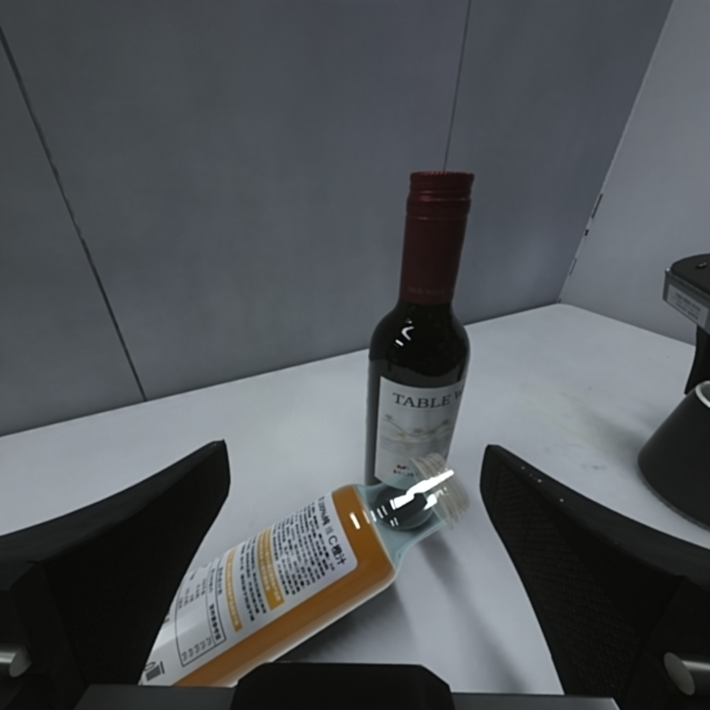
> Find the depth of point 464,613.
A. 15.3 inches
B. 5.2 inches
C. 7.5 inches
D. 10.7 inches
C
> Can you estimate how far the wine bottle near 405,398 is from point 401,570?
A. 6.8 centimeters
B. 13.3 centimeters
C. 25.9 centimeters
B
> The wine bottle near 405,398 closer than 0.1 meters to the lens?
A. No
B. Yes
A
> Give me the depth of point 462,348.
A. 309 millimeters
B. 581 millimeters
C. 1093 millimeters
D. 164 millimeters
D
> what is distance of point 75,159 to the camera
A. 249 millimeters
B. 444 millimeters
A
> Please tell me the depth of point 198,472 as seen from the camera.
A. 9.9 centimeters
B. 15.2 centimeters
A
